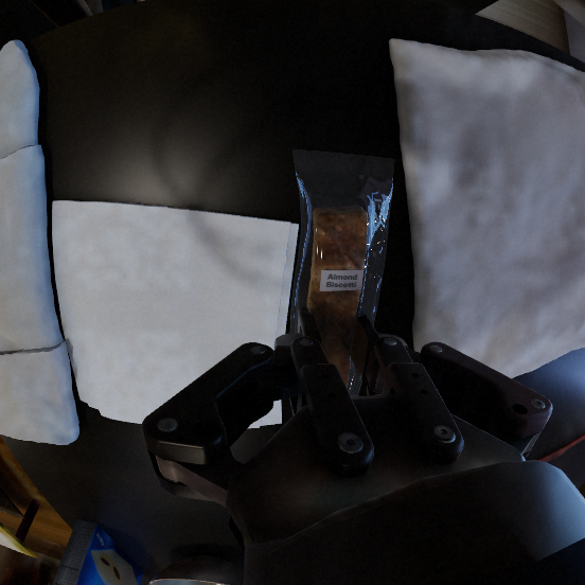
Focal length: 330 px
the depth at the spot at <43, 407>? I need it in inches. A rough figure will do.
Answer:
8 in.
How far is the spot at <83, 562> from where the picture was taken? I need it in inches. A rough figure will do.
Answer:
10 in.
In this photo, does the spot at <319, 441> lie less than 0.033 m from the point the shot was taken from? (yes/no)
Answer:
No.
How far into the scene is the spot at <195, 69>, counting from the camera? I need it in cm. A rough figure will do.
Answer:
16 cm.
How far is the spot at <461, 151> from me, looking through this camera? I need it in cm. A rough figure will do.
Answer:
17 cm.
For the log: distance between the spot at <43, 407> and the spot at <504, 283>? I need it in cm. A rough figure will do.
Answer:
37 cm.
